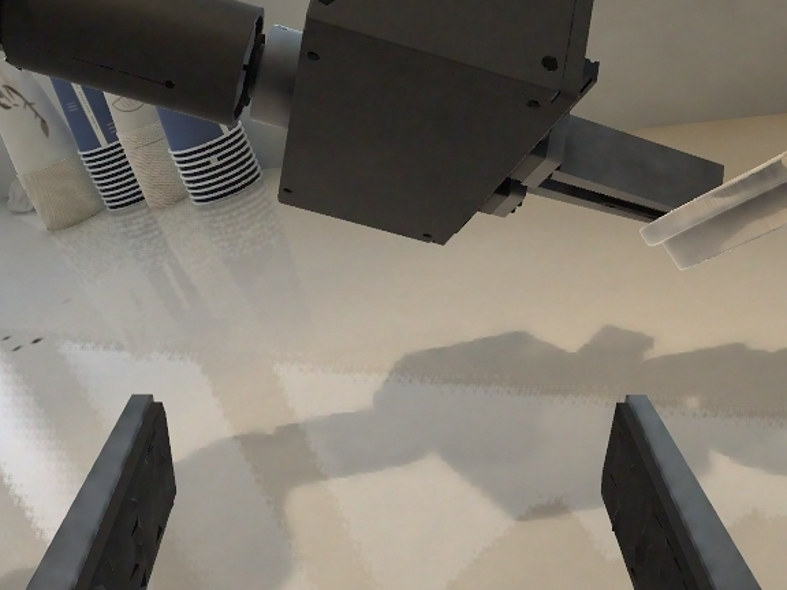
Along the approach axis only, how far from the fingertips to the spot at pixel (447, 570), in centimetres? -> 10 centimetres ahead.
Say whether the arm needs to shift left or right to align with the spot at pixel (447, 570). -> Right, judging by the image.
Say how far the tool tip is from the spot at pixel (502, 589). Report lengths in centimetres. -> Around 17 centimetres, I'd say.
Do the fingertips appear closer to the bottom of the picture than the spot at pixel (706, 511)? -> No.
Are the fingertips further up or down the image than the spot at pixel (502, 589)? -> The fingertips are further up in the image.
